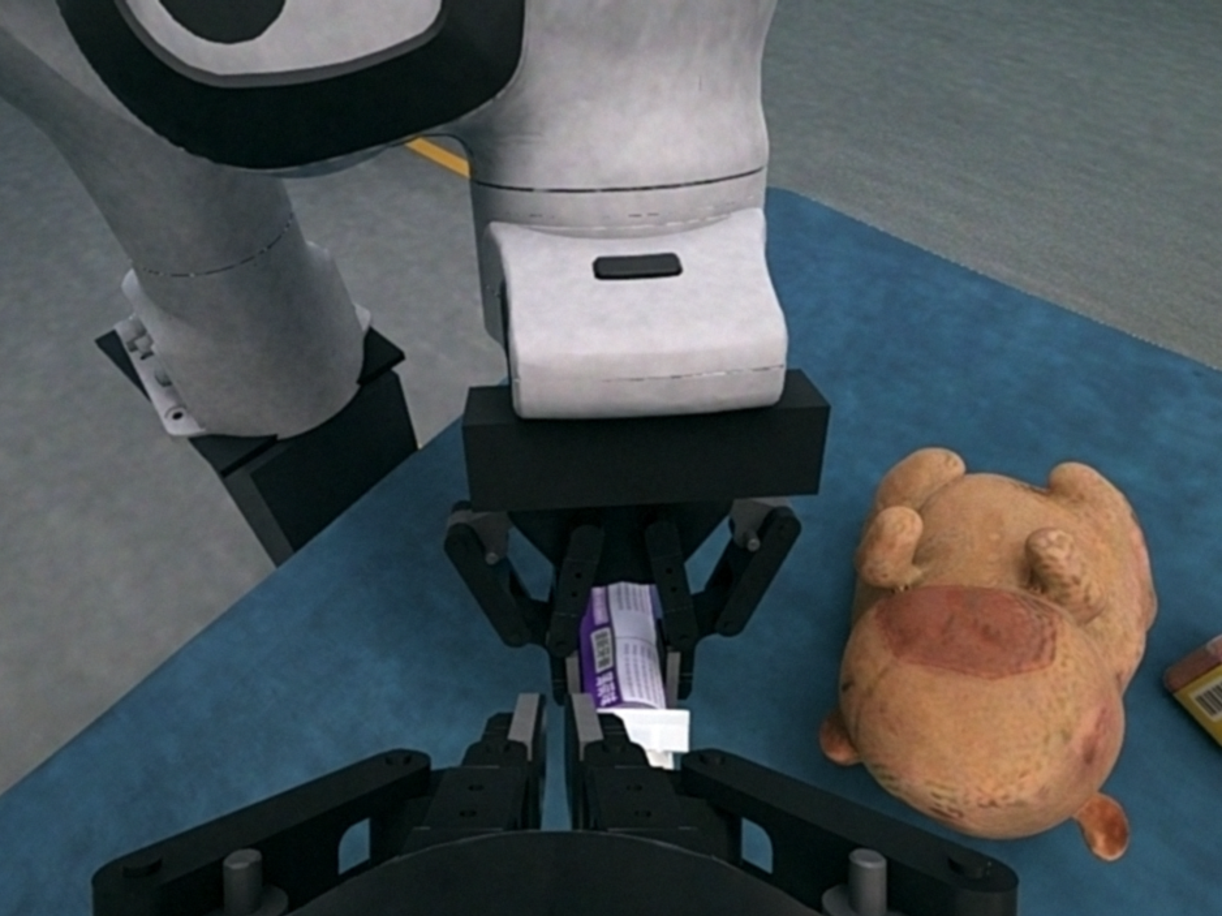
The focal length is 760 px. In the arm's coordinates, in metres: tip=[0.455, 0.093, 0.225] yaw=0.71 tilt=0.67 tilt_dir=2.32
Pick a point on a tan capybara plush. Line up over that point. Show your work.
Tan capybara plush: pixel (1019, 699)
Going straight down, the gripper lands at: (570, 902)
Offset right in the image ≈ 0.177 m
Offset up in the image ≈ 0.050 m
Image right, in the arm's axes = (cos(yaw), sin(yaw)) = (cos(0.71), sin(0.71)) = (0.758, 0.652)
Image up, in the arm's axes = (-sin(yaw), cos(yaw)) = (-0.652, 0.758)
Move = offset right * image right + offset up * image up = 0.177 * (0.758, 0.652) + 0.050 * (-0.652, 0.758) = (0.102, 0.153) m
New position = tip + move = (0.455, 0.093) + (0.102, 0.153) = (0.557, 0.246) m
Distance to move = sqrt(0.102^2 + 0.153^2) = 0.184 m
Already lined up (within 0.02 m)? 0.184 >= 0.02, so no
